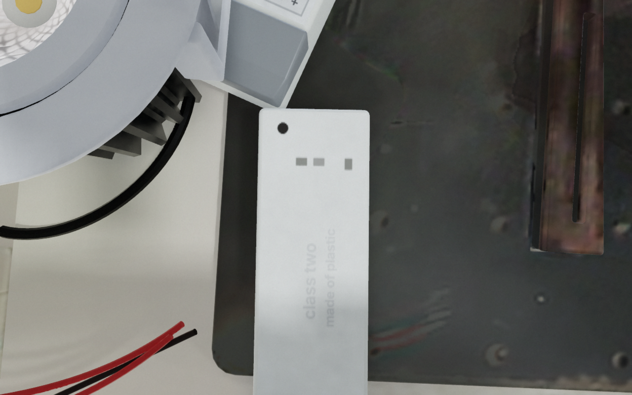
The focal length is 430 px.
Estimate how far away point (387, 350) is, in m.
0.135
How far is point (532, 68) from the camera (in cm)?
14.1
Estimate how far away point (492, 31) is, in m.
0.142
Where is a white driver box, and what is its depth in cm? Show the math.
Location: (318, 228)
Endpoints: (256, 251), (368, 252)
Size in the image = √((368 - 256)² + (252 - 251)²) = 112 px
Actual size ≈ 3.0 cm
Depth = focal length × actual size / size in the image = 430 × 3.0 / 112 = 11.5 cm
